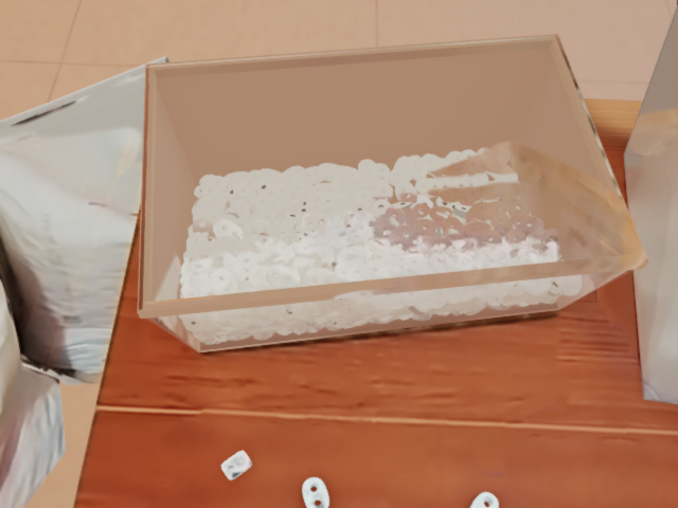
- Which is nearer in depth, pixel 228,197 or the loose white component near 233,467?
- The loose white component near 233,467
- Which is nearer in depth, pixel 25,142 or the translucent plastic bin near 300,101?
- The translucent plastic bin near 300,101
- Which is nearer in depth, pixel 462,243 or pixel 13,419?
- Pixel 462,243
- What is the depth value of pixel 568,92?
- 46.0 cm
